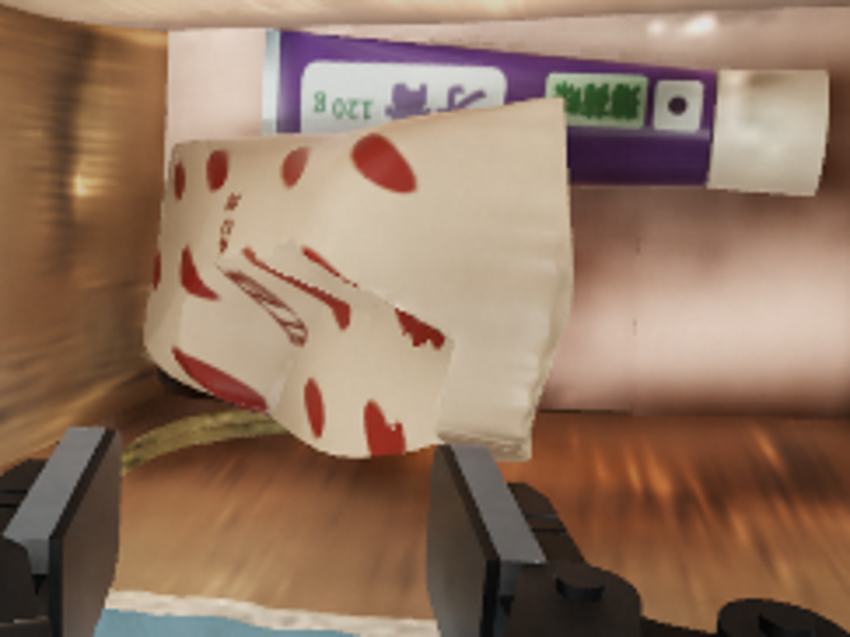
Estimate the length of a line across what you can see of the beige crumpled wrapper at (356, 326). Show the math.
Physical size ≈ 7.5 cm
Opposite edges: (356, 130), (356, 458)
Apparent size = 458 − 130 = 328 px
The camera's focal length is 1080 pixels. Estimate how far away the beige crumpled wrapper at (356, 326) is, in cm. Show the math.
Depth = focal length × physical size / apparent size = 1080 × 7.5 / 328 = 24.7 cm
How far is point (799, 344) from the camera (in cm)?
32.0
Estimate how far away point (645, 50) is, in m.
0.324
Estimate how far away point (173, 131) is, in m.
0.358
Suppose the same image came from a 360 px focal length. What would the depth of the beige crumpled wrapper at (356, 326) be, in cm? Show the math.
Depth = focal length × physical size / apparent size = 360 × 7.5 / 328 = 8.2 cm
